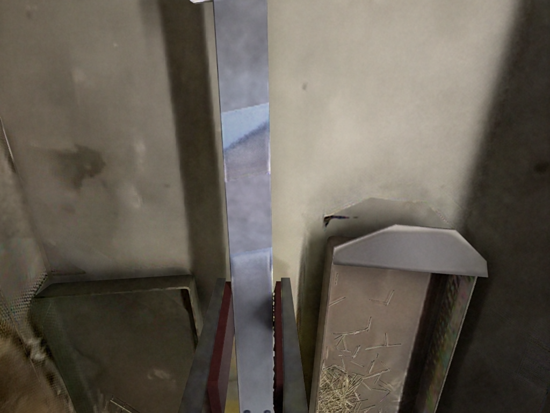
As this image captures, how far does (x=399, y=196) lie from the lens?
0.519 ft

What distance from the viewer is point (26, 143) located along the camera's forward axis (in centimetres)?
15.2

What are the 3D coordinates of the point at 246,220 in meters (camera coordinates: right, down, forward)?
(-0.010, 0.005, 0.115)

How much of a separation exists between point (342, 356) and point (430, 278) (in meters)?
0.068

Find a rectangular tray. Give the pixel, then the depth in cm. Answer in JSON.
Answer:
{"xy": [404, 324], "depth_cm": 18.5}

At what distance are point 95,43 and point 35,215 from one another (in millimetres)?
91

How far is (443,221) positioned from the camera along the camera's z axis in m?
0.163

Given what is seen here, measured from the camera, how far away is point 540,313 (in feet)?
0.600

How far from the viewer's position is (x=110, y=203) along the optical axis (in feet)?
0.535

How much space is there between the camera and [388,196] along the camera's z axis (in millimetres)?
158

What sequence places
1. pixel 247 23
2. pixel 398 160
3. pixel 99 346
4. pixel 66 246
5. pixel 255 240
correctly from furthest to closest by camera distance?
pixel 99 346 > pixel 66 246 > pixel 398 160 > pixel 255 240 > pixel 247 23

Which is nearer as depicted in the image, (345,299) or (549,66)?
(549,66)

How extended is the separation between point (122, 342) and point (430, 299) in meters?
0.176

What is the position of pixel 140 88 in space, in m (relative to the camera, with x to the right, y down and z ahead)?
(-0.057, -0.050, 0.141)

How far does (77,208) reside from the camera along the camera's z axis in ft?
0.541

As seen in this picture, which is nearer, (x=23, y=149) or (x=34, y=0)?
(x=34, y=0)

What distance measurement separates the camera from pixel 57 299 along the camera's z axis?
0.609 feet

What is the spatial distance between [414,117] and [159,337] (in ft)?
0.583
